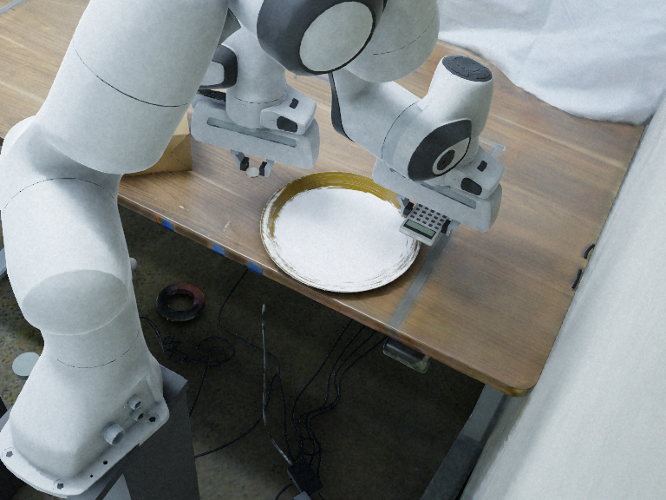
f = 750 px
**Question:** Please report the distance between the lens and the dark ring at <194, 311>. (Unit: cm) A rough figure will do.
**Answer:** 211 centimeters.

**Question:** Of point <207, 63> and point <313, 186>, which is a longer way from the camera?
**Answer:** Point <313, 186>.

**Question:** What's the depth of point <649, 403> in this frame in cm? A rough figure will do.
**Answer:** 32 centimeters.

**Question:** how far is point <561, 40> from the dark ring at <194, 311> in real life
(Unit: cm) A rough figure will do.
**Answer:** 121 centimeters.

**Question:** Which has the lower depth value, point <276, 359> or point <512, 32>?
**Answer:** Point <512, 32>.

